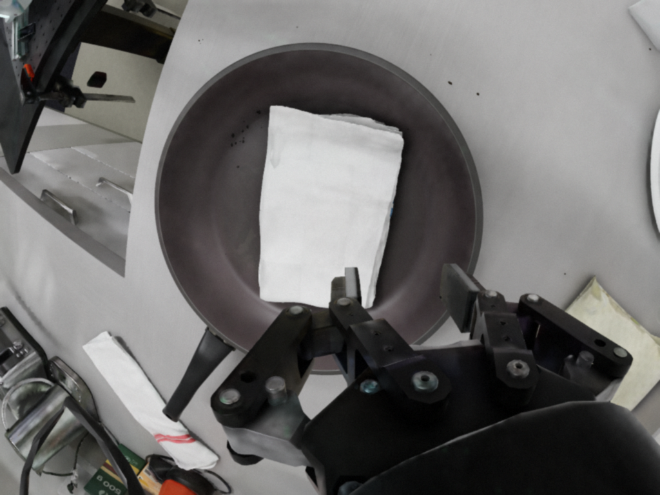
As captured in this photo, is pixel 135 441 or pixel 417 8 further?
pixel 135 441

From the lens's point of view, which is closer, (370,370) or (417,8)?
(370,370)

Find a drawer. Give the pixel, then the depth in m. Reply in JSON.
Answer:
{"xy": [72, 165], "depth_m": 0.745}

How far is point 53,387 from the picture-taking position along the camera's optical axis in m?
0.54

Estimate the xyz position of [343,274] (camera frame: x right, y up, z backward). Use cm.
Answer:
(1.3, -2.5, -30.1)

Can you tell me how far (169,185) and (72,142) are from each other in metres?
1.13

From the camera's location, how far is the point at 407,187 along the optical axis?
0.29 metres

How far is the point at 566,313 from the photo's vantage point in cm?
10.0

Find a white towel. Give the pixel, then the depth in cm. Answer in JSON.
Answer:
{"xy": [143, 390], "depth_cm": 47.4}

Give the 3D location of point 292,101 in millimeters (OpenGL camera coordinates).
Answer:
(-36, 143, -287)

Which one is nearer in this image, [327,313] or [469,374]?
[469,374]

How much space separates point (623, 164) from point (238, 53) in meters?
0.44

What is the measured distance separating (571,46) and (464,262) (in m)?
0.26

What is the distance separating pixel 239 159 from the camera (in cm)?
31.6

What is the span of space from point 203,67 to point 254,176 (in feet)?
0.47

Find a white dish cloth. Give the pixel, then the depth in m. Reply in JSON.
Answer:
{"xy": [345, 186], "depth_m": 0.280}

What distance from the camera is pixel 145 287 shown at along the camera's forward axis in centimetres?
40.5

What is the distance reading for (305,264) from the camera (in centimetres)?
30.3

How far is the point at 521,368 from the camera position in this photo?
66 millimetres

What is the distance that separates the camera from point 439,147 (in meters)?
0.25
